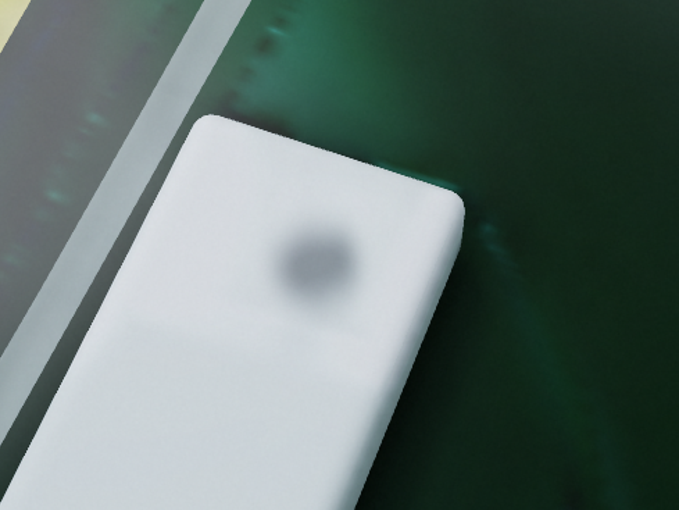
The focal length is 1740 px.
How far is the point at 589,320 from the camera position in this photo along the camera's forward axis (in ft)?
1.336

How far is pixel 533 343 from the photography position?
1.326ft

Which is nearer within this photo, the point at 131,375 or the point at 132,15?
the point at 131,375

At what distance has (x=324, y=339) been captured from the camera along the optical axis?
0.377m

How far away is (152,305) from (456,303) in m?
0.074

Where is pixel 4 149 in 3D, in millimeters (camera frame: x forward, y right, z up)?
(431, -83, 26)

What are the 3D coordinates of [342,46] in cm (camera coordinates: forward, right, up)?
(44.6, 0.1, 5.3)

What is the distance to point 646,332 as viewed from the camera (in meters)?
0.406

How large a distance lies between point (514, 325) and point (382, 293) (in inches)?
1.57

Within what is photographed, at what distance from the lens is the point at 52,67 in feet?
1.453

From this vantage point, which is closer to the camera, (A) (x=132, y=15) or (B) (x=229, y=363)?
(B) (x=229, y=363)

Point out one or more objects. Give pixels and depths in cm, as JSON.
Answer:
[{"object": "white rectangular slab", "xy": [171, 487], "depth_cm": 36.1}]

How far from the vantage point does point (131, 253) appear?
389 mm

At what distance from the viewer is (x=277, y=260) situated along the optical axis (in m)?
0.387

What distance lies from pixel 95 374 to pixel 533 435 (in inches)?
3.91

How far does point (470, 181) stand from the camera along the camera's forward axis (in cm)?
42.6
